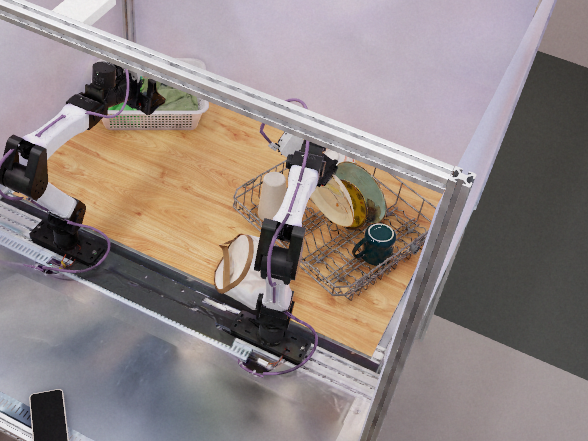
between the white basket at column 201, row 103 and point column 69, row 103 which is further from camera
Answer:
From the camera's viewpoint, the farther of the white basket at column 201, row 103 and point column 69, row 103 is the white basket at column 201, row 103.
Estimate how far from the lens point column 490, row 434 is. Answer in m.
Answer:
The camera sees point column 490, row 434 at a depth of 2.9 m.
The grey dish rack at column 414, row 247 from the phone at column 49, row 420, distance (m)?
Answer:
In the real scene, the grey dish rack at column 414, row 247 and the phone at column 49, row 420 are separated by 1.0 m, point to point.
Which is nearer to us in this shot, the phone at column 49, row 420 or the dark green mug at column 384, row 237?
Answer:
Looking at the phone at column 49, row 420 and the dark green mug at column 384, row 237, the camera sits closer to the phone.
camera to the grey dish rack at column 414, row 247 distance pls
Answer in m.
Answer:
In this image, the depth of the grey dish rack at column 414, row 247 is roughly 2.3 m.
